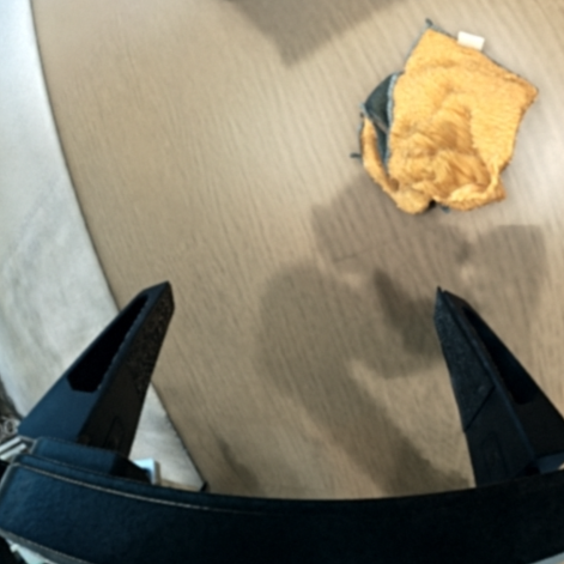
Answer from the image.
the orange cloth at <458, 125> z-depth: 21.9 centimetres.
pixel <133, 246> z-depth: 50.5 centimetres.
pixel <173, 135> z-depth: 40.4 centimetres.
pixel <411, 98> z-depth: 23.8 centimetres.
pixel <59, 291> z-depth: 68.7 centimetres.
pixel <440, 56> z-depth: 22.7 centimetres.
